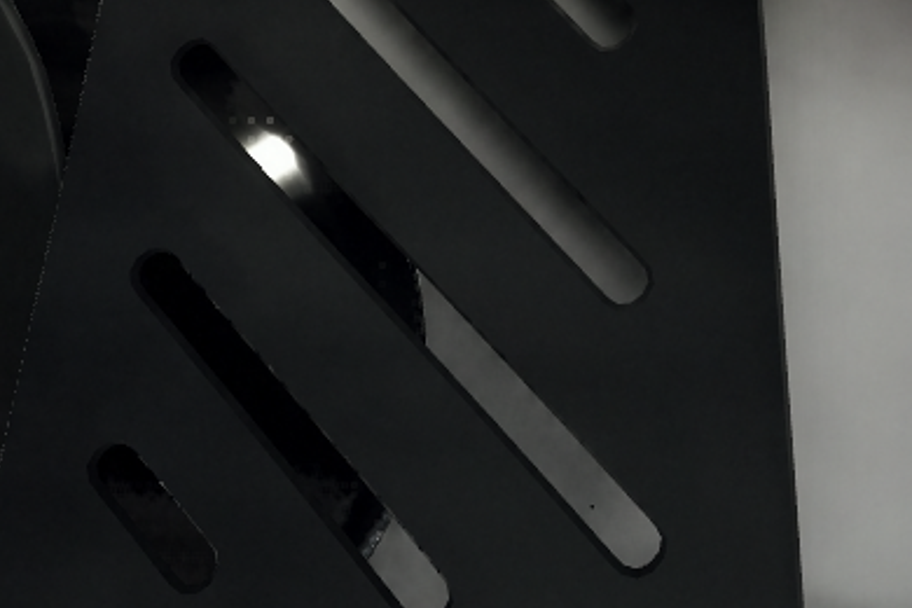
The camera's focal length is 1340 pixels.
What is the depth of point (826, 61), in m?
0.143
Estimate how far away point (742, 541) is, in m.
0.118
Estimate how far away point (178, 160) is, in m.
0.139
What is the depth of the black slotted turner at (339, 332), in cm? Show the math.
Physical span ≈ 7.3 cm
Endpoints: (28, 332), (785, 332)
Span in pixels = 785 - 28 = 757 px
Depth = focal length · physical span / span in pixels = 1340 · 7.3 / 757 = 12.9 cm
